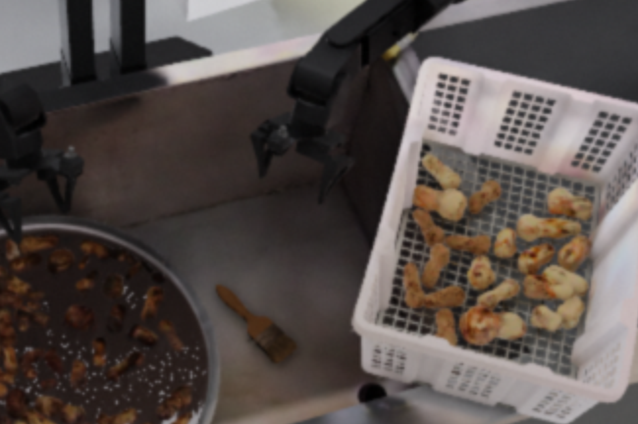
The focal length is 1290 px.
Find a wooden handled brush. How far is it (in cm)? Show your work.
Pixel: (262, 336)
Endpoints: (217, 284), (287, 355)
Size in pixels = √((287 - 217)² + (355 - 284)²) = 100 px
Physical size ≈ 17.5 cm
Distance = focal length × physical size / size in pixels = 1290 × 17.5 / 100 = 225.8 cm
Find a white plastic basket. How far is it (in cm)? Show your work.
Pixel: (574, 120)
Endpoints: (477, 402), (556, 84)
Size in pixels = √((556 - 477)² + (402 - 84)²) = 328 px
Physical size ≈ 47.2 cm
Distance = focal length × physical size / size in pixels = 1290 × 47.2 / 328 = 185.6 cm
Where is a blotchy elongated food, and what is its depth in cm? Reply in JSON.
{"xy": [548, 289], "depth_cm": 180.0}
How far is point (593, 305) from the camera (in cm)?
180.1
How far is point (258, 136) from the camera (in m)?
1.904
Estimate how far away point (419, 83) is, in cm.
184.5
